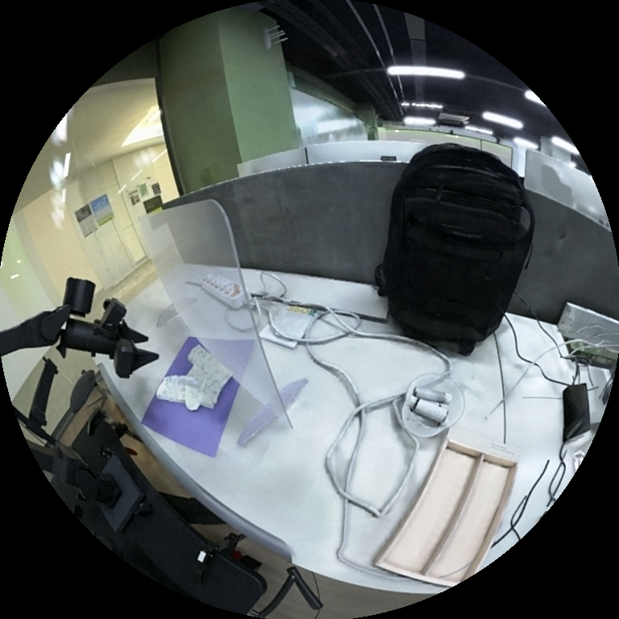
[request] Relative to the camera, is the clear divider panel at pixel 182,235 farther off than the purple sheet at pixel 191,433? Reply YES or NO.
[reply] NO
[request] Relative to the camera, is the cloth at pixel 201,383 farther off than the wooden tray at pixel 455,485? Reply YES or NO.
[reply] YES
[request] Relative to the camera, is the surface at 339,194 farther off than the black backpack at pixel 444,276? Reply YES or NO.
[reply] YES
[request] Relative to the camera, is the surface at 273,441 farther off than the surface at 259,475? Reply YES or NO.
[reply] YES
